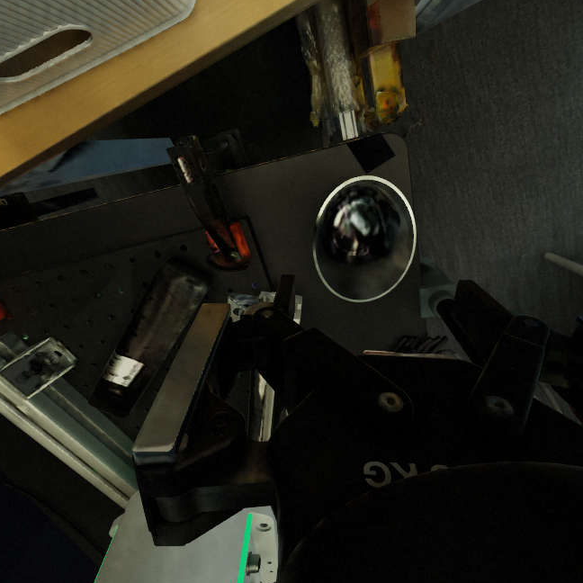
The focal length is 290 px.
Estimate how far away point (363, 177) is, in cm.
18.8
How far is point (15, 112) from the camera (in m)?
0.32
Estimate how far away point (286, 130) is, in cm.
99.3
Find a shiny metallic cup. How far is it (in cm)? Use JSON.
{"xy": [361, 237], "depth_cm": 26.5}
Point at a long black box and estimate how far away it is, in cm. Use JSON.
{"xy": [115, 391], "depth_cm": 29.6}
